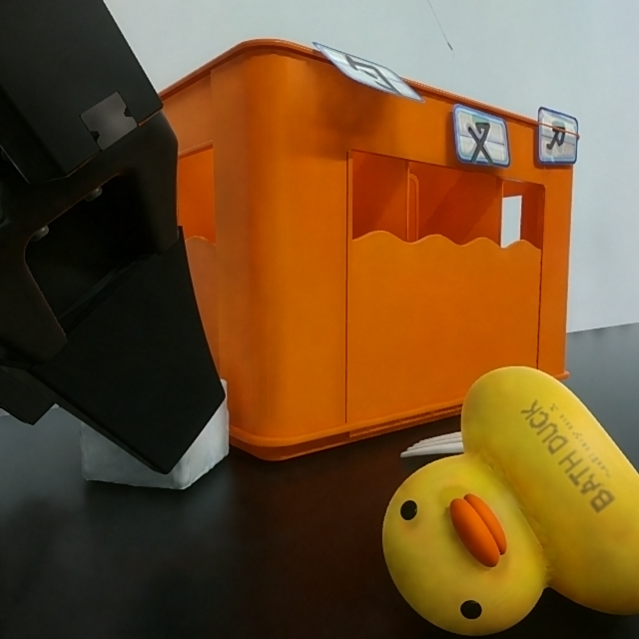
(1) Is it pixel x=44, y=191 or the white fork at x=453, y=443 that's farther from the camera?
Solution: The more distant is the white fork at x=453, y=443.
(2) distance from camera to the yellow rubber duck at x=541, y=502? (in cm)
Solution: Depth: 8.2 centimetres.
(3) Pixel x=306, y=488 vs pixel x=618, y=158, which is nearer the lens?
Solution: Pixel x=306, y=488 is nearer the lens.
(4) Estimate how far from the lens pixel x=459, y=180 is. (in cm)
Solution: Approximately 25.7 centimetres.
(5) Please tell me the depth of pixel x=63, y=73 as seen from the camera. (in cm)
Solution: It's about 6.5 centimetres away.
